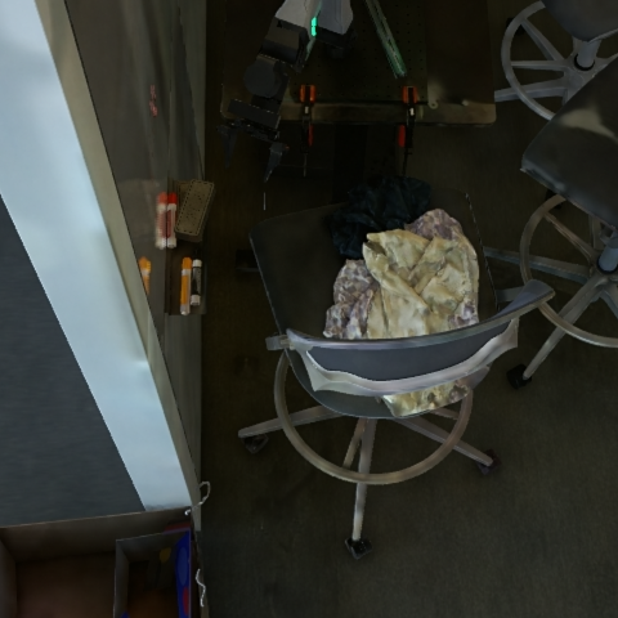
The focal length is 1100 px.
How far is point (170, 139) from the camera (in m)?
2.30
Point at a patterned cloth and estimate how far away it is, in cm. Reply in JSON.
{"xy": [362, 290], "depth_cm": 232.5}
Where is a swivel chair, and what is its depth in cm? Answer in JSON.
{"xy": [348, 377], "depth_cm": 208.8}
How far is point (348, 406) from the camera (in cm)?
225.6
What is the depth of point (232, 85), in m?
2.40
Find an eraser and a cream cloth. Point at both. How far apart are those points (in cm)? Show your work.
Eraser: pixel (188, 219), depth ≈ 214.6 cm
Cream cloth: pixel (407, 283), depth ≈ 231.0 cm
Difference in the image plane ≈ 44.0 cm
Depth difference = 231.0 - 214.6 = 16.4 cm
Total distance = √(difference in the image plane² + depth difference²) = √(44.0² + 16.4²) = 47.0 cm
